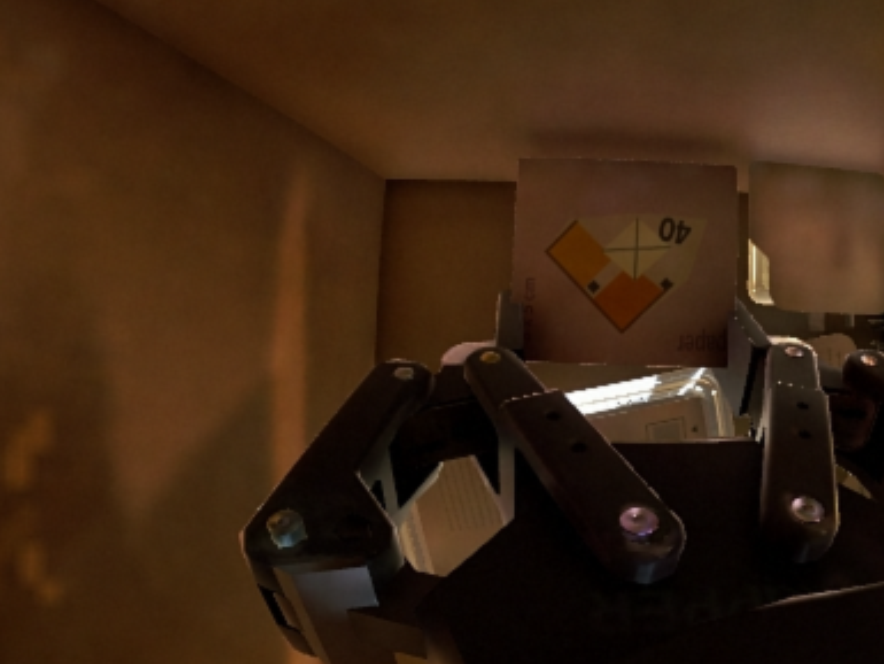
the pale pink box at (584, 260) physical width: 6 centimetres.
the pale pink box at (584, 260) observed depth: 15 centimetres.
